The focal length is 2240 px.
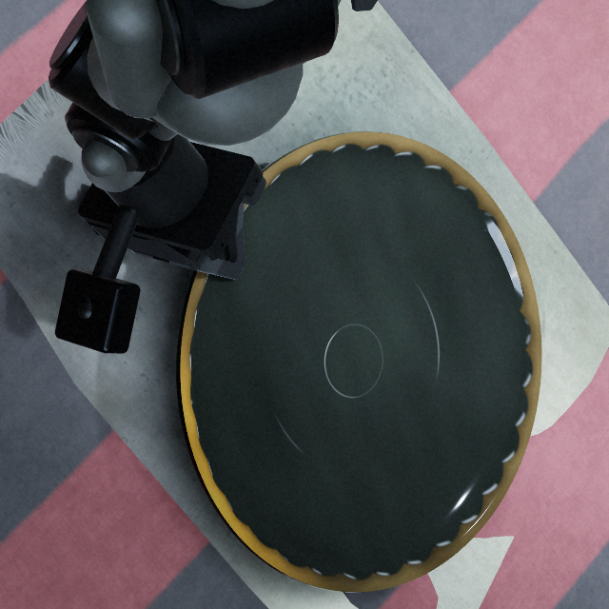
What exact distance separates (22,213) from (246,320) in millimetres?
157

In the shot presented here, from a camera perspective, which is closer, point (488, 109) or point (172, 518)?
point (172, 518)

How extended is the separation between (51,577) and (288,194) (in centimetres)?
28.4

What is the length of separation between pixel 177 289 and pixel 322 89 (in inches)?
7.06

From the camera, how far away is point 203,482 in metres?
1.384

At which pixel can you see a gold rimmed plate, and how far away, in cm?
[425,301], 151.0 cm

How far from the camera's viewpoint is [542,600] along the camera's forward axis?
1.600m

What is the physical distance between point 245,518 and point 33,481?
0.444 ft

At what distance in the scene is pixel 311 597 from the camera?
4.889ft

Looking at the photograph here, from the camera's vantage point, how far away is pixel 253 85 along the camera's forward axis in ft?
3.097

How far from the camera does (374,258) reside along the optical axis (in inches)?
58.38

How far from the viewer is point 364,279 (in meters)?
1.479

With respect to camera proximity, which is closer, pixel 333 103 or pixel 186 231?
pixel 186 231

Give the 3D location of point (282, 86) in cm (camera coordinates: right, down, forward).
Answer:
(-1.0, -9.3, 95.4)

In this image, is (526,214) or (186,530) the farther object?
(526,214)

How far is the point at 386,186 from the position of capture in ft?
4.865

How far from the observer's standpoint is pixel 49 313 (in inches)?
54.84

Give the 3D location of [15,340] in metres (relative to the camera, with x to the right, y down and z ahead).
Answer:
(-0.178, 0.022, 1.380)
